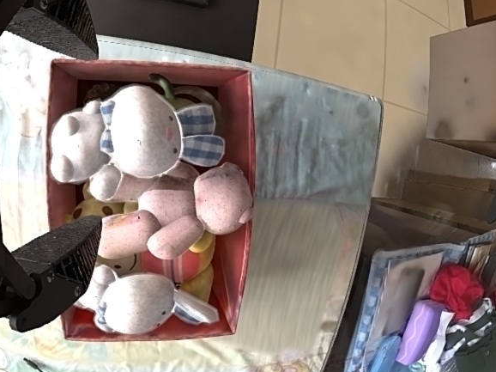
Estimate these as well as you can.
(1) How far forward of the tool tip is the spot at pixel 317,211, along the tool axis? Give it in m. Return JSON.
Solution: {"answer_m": 0.291}
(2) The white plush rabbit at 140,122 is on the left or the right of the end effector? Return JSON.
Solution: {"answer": "right"}
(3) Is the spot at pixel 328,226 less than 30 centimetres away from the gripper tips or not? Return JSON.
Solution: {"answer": false}
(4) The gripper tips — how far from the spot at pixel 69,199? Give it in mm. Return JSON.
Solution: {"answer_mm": 192}
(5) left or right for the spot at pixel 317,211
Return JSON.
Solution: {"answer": "right"}
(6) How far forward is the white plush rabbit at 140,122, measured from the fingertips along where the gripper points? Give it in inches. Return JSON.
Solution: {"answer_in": 0.8}
